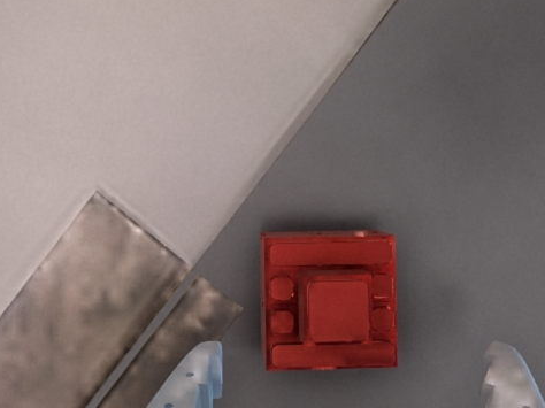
Prompt: Is pixel 5,118 within 0.037 m of the gripper's line of approach?
Response: no

Prompt: how much further forward from the gripper tips to pixel 5,118
No need to be exact. Answer in a sentence.
Response: Pixel 5,118 lies ahead of the gripper tips, along the gripper axis, by 0.05 m.

